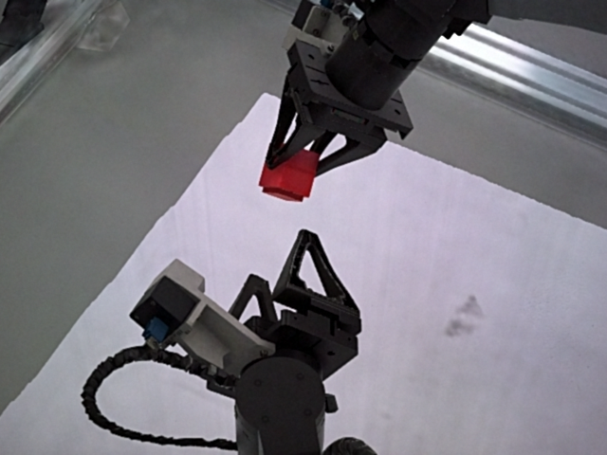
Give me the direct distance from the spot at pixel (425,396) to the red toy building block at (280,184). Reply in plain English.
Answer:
It's about 0.22 metres.
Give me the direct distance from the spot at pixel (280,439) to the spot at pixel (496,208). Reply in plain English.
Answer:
It's about 0.57 metres.
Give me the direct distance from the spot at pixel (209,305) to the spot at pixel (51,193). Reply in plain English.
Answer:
It's about 1.25 metres.
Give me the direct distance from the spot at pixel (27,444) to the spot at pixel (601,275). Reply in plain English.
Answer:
It's about 0.51 metres.
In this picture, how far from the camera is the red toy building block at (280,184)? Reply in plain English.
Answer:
The camera is 1.43 metres from the red toy building block at (280,184).
